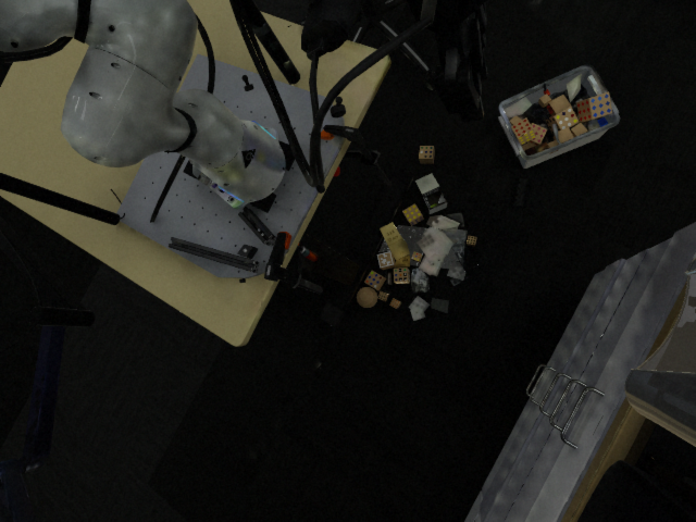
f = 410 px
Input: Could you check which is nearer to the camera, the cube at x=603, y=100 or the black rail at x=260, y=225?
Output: It's the black rail.
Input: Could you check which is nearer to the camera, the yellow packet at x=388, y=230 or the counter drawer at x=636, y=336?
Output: It's the counter drawer.
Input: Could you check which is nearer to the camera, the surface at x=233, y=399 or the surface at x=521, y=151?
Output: It's the surface at x=521, y=151.
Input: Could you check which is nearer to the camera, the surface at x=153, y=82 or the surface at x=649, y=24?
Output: It's the surface at x=153, y=82.
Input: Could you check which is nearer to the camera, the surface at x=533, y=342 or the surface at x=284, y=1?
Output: It's the surface at x=533, y=342.
